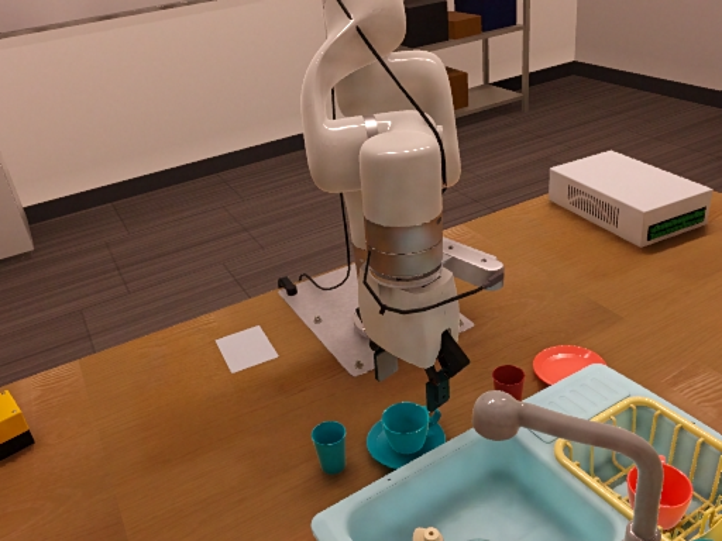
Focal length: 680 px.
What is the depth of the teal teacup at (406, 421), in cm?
88.8
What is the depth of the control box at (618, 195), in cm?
126.7
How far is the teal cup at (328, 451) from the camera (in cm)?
79.8
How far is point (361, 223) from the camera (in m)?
0.967
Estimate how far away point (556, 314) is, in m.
1.068
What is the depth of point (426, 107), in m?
0.933
